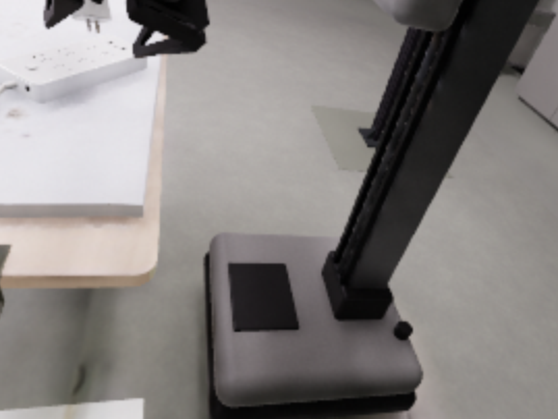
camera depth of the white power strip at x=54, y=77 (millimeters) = 629
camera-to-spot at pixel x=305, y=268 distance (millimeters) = 1142
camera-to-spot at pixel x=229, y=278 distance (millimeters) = 1064
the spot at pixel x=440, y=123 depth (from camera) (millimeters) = 734
